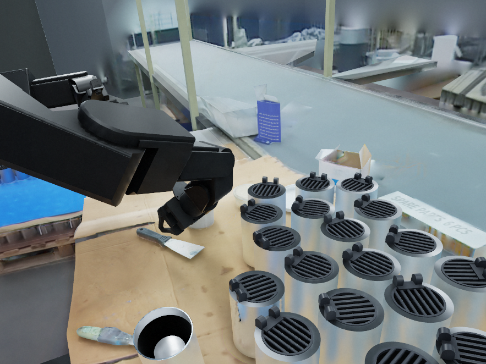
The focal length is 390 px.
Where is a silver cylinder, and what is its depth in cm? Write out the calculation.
Location: (285, 341)
Edges: (255, 360), (319, 360)
Size in the image = 319 - 255 = 64 px
True size: about 8.0 cm
Depth = focal length * true size / size in the image = 390 * 8.0 / 64 = 48.8 cm
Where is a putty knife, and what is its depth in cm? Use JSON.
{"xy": [187, 248], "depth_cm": 86.9}
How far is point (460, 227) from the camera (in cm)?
88.2
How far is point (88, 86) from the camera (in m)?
1.01
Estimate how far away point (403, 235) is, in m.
0.66
